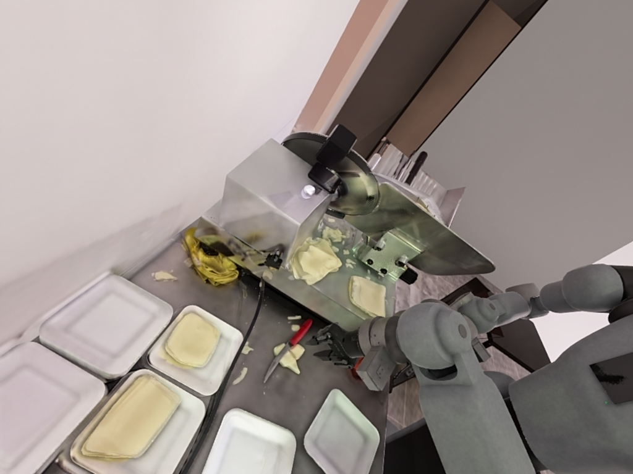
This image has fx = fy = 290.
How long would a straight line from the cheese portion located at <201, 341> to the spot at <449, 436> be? 46.3 centimetres
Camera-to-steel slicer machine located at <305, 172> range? 64.3 centimetres
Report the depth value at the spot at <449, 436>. 39.0 centimetres
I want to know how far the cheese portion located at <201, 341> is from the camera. 58.5 centimetres
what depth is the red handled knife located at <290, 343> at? 69.9 centimetres
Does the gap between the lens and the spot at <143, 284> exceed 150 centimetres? No
